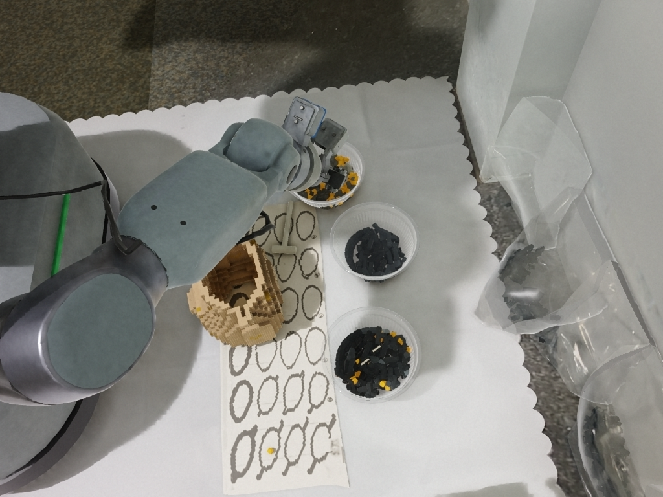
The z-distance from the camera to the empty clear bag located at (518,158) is 87.1cm.
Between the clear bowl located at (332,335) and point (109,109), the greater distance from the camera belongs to point (109,109).
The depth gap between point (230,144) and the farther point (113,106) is 50.3cm.
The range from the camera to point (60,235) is 76.3cm.
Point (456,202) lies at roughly 100.8cm from the camera.
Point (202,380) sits 87.7cm from the camera.
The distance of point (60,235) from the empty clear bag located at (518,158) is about 68.0cm.
